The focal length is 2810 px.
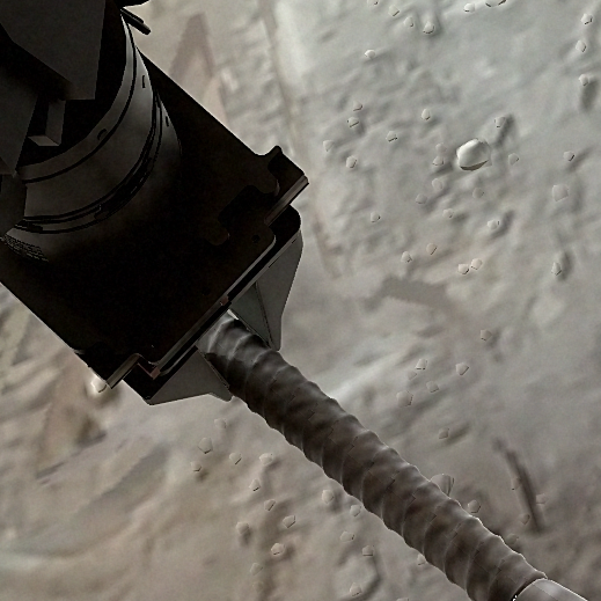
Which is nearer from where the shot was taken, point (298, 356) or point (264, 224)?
point (264, 224)

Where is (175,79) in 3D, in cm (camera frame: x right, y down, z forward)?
(-4.6, -8.1, 102.4)

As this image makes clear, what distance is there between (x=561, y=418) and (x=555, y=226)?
0.073m

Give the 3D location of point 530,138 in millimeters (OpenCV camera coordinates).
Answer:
(78, -55, 952)

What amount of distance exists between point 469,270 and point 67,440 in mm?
150

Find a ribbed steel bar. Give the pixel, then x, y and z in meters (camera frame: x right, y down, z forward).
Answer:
(532,599), at (0.064, 0.082, 0.774)

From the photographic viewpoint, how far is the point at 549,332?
909mm

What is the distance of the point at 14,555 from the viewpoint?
944mm

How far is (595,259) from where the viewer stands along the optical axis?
0.917 metres

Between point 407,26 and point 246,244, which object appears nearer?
point 246,244

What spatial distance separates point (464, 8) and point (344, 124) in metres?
0.059

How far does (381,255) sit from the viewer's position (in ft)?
3.120

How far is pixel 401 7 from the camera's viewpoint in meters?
1.002

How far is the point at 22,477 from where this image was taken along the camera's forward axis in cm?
96.0

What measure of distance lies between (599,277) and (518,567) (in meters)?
0.158

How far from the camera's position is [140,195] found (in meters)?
0.733

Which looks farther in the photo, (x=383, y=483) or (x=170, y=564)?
(x=170, y=564)

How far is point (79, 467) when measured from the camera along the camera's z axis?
95.3 centimetres
